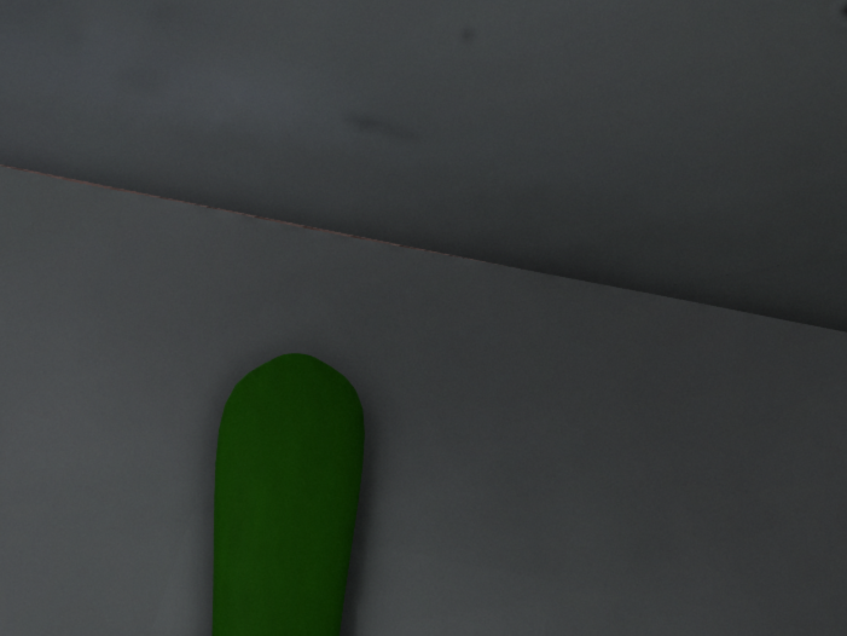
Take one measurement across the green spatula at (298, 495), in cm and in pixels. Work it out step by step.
Real span ≈ 2.6 cm
Edge pixels: (214, 492), (358, 498)
Span in pixels = √((358 - 214)² + (498 - 492)²) = 144 px
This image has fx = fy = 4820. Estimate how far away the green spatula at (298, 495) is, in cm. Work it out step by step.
Depth = focal length × real span / span in pixels = 4820 × 2.6 / 144 = 87.0 cm
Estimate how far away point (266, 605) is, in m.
0.855
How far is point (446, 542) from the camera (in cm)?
87.2
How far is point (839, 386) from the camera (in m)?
0.894
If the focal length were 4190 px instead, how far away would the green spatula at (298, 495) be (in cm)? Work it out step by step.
Depth = focal length × real span / span in pixels = 4190 × 2.6 / 144 = 75.7 cm
